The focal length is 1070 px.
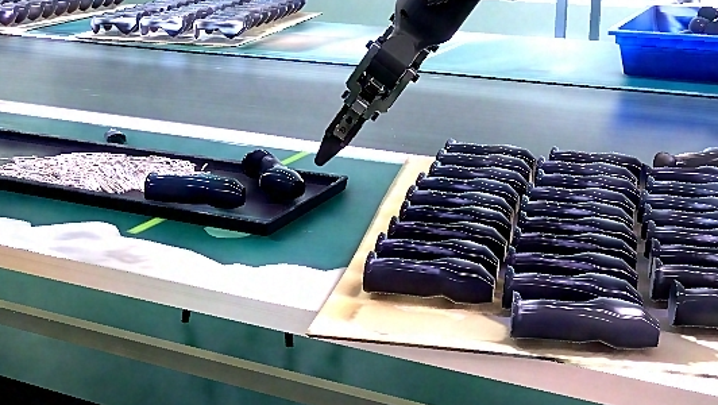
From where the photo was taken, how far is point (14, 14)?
1980mm

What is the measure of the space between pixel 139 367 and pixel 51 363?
8.06 inches

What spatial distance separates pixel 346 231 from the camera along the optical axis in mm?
887

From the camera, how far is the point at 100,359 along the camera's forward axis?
243.5 cm

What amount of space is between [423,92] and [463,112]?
0.131m

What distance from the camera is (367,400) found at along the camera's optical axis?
183.4 centimetres

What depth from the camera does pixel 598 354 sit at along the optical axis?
0.661 m

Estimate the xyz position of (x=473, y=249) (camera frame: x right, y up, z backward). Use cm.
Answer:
(8.0, -3.3, -76.0)

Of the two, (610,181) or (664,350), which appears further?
(610,181)

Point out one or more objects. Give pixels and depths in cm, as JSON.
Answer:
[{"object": "handles", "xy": [227, 19], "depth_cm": 182.9}]

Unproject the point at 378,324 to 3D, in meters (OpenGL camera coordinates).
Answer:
(0.013, -0.079, -0.699)

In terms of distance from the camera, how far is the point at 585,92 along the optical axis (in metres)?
1.450

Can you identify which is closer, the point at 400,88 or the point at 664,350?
the point at 664,350

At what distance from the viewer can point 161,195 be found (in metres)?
0.921

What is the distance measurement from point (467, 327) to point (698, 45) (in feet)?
3.041

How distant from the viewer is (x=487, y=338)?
2.236 ft

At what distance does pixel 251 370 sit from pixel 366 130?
0.817m

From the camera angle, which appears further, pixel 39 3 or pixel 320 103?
pixel 39 3
